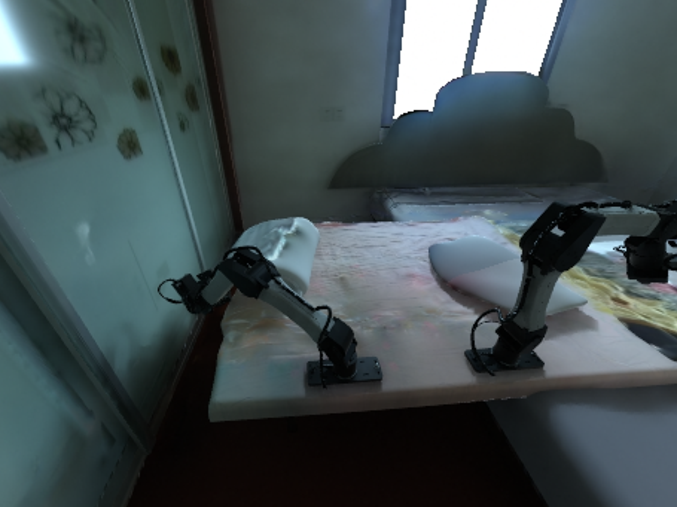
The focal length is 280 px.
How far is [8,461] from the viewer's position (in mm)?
532

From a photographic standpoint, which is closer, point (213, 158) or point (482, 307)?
point (482, 307)

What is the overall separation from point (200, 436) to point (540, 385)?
3.645 ft

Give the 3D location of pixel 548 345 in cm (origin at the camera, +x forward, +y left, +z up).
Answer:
(89.4, -63.1, -27.9)

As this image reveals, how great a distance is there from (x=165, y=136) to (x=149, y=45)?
38.7cm

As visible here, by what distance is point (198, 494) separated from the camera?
0.853 metres

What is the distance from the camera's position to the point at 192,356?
128.0 centimetres

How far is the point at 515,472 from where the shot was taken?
0.931 meters

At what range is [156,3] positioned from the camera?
117.2 centimetres

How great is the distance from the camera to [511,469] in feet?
3.117

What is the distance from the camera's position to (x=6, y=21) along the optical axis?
0.509 meters

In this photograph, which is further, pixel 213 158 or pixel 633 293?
pixel 213 158

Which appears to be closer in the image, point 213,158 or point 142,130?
point 142,130

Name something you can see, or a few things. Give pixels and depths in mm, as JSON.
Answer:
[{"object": "pillow", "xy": [499, 281], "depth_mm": 1063}, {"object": "crumpled patterned blanket", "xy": [649, 311], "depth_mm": 1053}]

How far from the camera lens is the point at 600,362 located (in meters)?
0.851

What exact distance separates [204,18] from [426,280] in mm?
1928

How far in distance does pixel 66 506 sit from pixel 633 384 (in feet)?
5.036

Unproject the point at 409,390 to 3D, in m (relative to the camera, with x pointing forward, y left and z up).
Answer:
(0.741, -0.181, -0.354)
